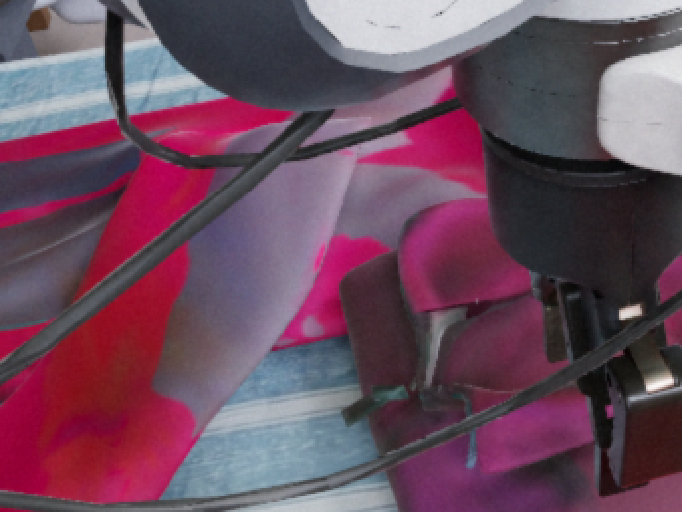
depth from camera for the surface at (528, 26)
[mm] 281 millimeters.
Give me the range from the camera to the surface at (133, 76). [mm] 961 millimeters.
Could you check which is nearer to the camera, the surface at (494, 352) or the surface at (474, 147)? The surface at (494, 352).
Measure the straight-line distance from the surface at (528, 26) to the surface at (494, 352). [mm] 314 millimeters.
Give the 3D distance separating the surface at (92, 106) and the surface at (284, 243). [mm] 315 millimeters.
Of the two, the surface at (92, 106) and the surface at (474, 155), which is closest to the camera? The surface at (474, 155).
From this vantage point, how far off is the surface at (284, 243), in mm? 700 millimeters.
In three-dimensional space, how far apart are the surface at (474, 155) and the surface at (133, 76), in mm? 342 millimeters.
